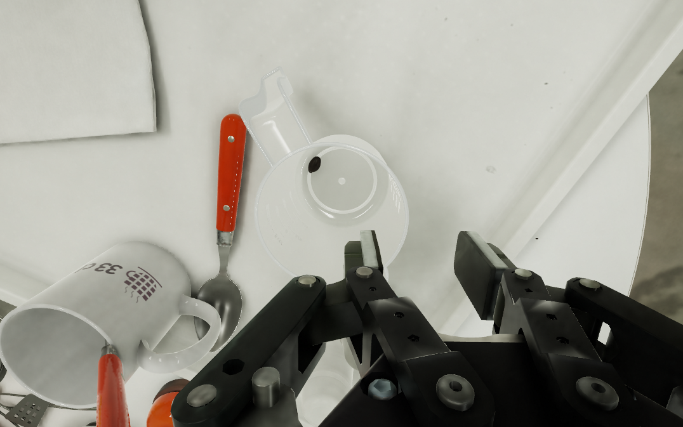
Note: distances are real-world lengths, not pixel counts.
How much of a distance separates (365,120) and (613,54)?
16.0cm

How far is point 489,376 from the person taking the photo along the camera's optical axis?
0.081m

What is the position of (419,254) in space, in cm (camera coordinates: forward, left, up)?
(29.0, -6.2, -3.2)

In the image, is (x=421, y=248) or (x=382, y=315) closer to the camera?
(x=382, y=315)

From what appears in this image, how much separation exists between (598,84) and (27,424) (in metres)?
0.595

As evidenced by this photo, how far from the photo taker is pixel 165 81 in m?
0.261

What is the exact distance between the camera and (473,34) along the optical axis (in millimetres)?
237

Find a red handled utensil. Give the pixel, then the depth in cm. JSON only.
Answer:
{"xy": [219, 289], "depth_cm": 31.2}

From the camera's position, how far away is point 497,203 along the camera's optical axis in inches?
10.71

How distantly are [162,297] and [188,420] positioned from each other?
0.232m

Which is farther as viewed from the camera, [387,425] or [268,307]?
[268,307]

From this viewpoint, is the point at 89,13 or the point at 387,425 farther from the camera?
the point at 89,13

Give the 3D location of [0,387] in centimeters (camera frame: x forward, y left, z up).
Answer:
(38.1, 35.0, -17.9)

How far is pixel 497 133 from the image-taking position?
0.839 ft

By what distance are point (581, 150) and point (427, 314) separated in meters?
0.164

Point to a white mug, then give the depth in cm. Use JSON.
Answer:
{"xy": [65, 344], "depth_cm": 27.2}

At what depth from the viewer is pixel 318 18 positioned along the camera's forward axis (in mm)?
241

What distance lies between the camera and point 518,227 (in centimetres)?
25.9

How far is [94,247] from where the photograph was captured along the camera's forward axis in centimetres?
31.0
